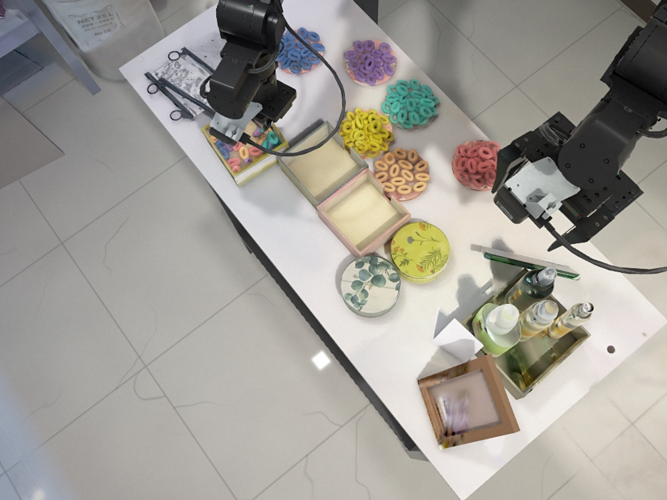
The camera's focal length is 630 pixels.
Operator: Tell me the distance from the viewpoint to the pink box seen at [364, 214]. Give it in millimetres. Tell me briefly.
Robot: I'd estimate 1125 mm.
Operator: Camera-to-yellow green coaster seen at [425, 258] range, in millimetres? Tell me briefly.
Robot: I'd say 1066 mm.
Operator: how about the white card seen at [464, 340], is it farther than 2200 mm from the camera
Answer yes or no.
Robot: no
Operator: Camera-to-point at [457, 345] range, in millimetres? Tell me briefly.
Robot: 1026 mm or so.
